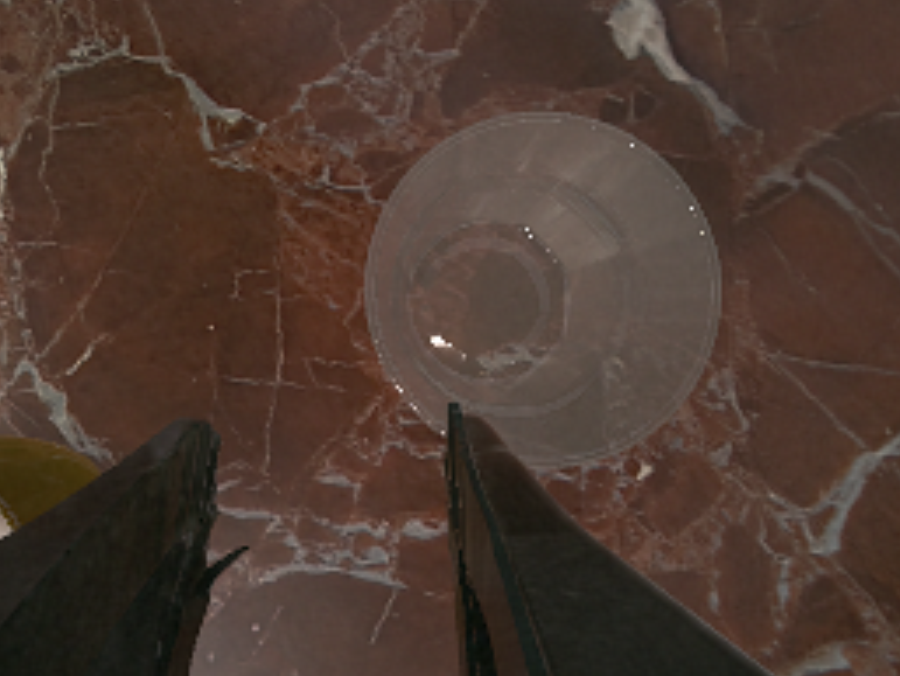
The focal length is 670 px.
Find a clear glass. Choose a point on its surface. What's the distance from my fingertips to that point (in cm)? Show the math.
Where the fingertips would meet: pixel (335, 458), depth ~ 9.5 cm
Clear glass: pixel (586, 327), depth ~ 21.8 cm
Forward = object depth - fingertip depth = 21.8 - 9.5 = 12.3 cm
Right of the fingertips ~ 7.2 cm
Down from the fingertips ~ -1.2 cm
Total distance = sqrt(forward**2 + right**2 + down**2) = sqrt(12.3**2 + 7.2**2 + (-1.2)**2) = 14.3 cm
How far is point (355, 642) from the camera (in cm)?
23.9
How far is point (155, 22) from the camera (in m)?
0.250
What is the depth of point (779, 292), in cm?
24.8
